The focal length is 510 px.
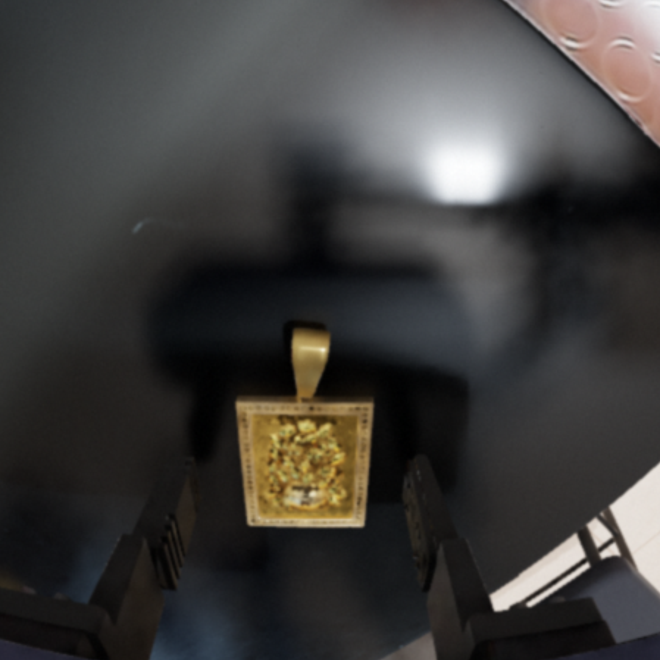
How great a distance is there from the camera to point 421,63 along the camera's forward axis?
0.108 meters

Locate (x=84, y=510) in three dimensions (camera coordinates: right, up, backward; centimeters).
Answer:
(-8.8, -6.4, -16.1)

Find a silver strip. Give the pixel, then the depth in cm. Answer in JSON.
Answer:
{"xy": [651, 72], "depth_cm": 10.6}

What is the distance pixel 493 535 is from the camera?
0.550 ft

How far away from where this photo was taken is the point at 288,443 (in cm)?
14.4

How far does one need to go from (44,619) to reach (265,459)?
0.083 meters

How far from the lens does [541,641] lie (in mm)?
72

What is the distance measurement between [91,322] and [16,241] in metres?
0.032

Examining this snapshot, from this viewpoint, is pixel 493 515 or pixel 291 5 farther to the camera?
pixel 493 515

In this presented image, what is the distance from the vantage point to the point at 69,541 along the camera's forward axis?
0.550 ft

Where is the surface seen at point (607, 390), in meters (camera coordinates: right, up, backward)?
(0.088, -0.018, -0.145)

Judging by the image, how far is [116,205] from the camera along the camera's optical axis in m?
0.120

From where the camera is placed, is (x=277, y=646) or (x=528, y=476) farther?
(x=277, y=646)

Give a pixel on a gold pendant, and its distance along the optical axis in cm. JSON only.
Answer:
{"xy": [325, 463], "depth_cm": 14.7}

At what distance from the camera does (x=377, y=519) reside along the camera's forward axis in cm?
16.2

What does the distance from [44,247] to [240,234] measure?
5.5 cm

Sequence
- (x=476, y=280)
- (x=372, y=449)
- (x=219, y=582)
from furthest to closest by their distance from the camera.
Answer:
(x=219, y=582) > (x=372, y=449) > (x=476, y=280)

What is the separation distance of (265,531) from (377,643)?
0.280ft

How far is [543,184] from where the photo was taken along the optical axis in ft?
0.394
